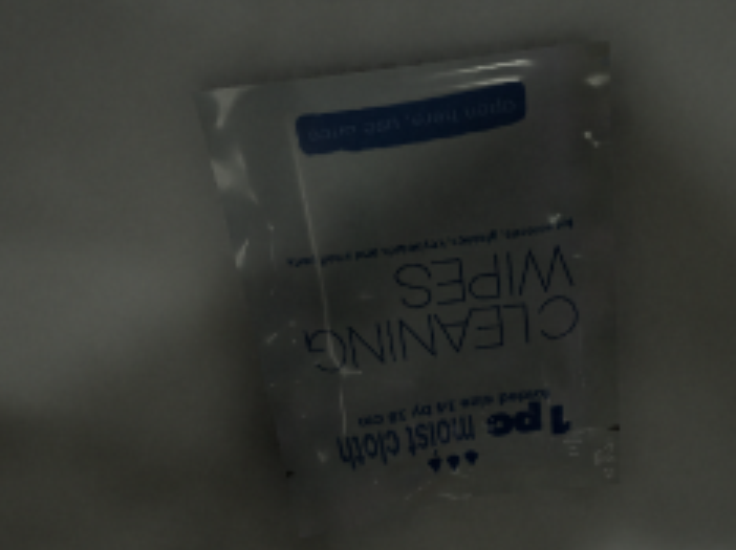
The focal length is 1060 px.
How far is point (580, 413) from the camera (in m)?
0.182
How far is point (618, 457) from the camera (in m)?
0.188
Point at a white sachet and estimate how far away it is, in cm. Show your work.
Position in the image: (451, 231)
Edge pixels: (248, 314), (615, 267)
Size in the image = √((615 − 248)² + (314 − 267)²) = 370 px
Real size ≈ 5.8 cm
Depth = focal length × real size ÷ size in the image = 1060 × 5.8 ÷ 370 = 16.6 cm
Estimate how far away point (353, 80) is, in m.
0.147
